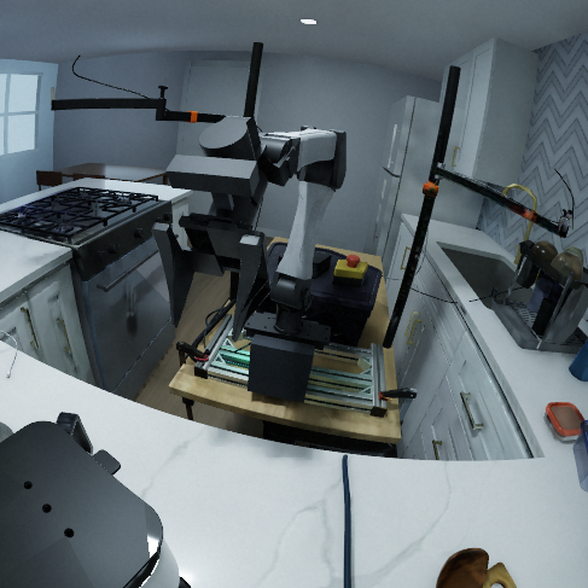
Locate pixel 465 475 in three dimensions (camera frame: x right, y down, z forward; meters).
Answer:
(0.281, 0.310, 0.457)

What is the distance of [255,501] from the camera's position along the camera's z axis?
0.404 m

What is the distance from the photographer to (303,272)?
67.4cm

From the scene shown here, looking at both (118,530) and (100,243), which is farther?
(100,243)

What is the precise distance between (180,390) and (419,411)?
3.088 feet

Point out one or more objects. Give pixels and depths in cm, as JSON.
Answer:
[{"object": "emergency stop box", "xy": [349, 267], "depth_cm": 99.6}, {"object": "dish rack", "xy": [513, 318], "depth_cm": 94.5}, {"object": "drawer", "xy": [447, 421], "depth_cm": 97.9}]

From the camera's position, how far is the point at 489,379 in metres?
0.781

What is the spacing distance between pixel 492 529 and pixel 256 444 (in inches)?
15.54

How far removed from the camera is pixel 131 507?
0.153m

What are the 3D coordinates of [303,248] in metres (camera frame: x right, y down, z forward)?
(0.019, -0.092, 0.670)

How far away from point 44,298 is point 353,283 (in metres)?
1.022

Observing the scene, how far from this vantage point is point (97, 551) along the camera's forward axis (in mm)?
122

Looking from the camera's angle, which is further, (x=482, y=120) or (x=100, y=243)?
(x=482, y=120)

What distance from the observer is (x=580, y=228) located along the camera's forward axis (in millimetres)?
1098

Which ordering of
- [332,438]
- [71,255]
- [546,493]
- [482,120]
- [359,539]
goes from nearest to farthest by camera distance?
[359,539]
[546,493]
[332,438]
[71,255]
[482,120]

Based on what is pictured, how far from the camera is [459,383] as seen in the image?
0.961 meters

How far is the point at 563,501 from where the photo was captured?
1.233 ft

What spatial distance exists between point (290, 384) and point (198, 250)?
0.485 metres
